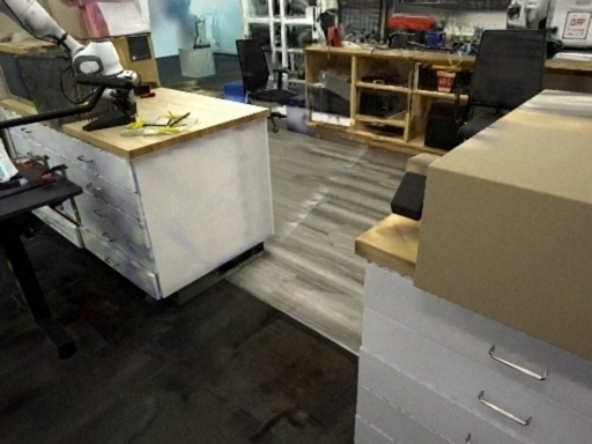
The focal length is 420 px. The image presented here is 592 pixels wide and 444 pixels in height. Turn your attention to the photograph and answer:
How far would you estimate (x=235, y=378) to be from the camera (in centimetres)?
177.5

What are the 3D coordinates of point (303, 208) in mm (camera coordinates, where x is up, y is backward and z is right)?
(98, -3122, 56)

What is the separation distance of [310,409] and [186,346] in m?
0.661

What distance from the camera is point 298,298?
7.275 ft

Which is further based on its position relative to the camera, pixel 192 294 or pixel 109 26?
pixel 109 26

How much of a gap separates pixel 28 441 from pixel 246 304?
3.412 ft

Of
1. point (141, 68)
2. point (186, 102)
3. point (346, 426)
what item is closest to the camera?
point (346, 426)

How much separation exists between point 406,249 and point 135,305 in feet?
5.519

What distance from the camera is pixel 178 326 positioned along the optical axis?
206.3 centimetres

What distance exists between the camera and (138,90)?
2.572 metres

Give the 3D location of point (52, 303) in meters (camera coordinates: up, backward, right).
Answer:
(-0.435, -2.251, -1.299)

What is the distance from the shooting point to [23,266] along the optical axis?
1.850 metres

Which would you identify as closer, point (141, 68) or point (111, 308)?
point (111, 308)

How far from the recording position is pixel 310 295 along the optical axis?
7.346ft

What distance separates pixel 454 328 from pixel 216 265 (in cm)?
157.1

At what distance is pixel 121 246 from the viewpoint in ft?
7.078

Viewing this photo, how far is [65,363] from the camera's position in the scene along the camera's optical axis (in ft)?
6.165
